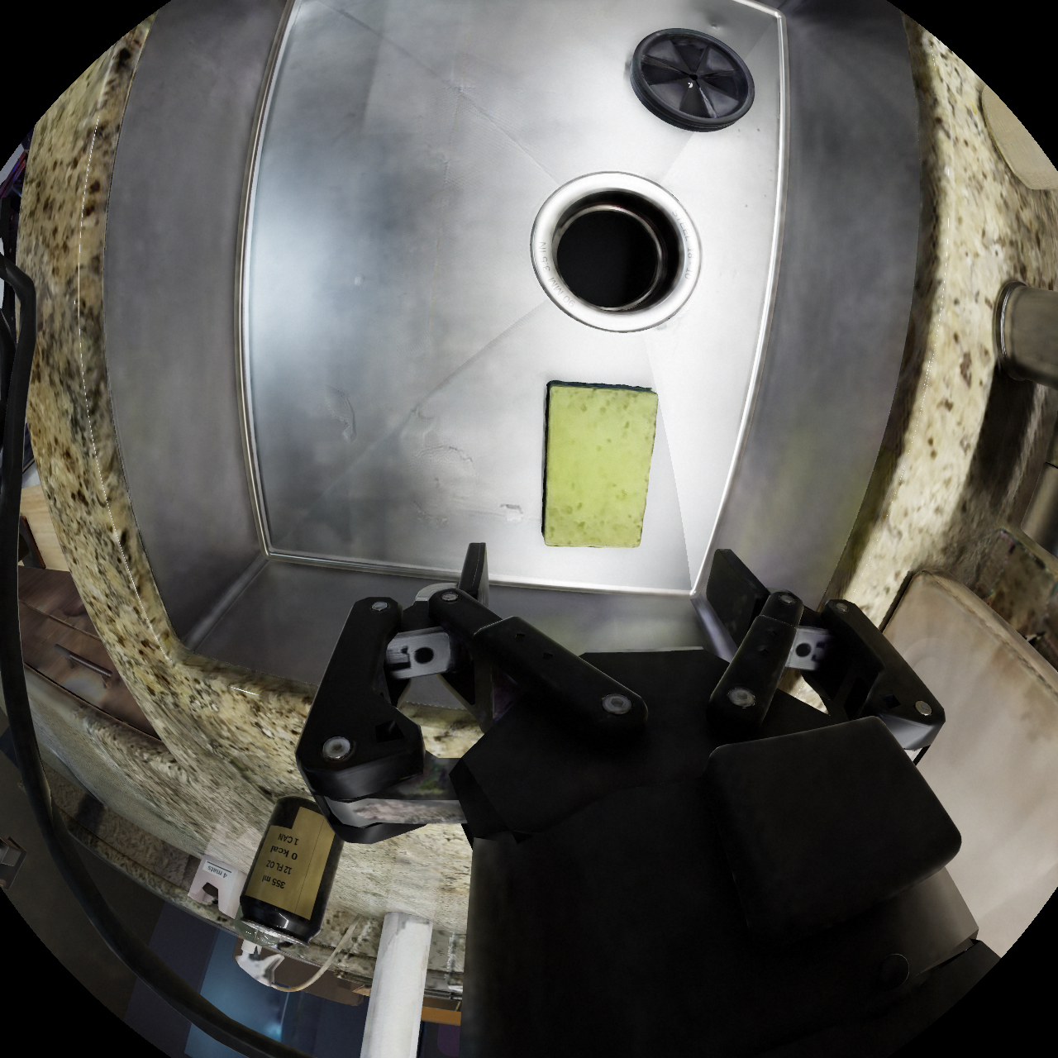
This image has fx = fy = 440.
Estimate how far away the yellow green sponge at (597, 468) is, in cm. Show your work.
True size ≈ 11.7 cm
Endpoints: (593, 547), (603, 383)
Size in the image = √((603 - 593)² + (547 - 383)²) = 164 px
Distance from the camera = focal length × true size / size in the image = 440 × 11.7 / 164 = 31.4 cm
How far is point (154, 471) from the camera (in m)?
0.20
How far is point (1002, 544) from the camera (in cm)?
15.3
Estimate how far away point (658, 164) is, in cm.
21.4
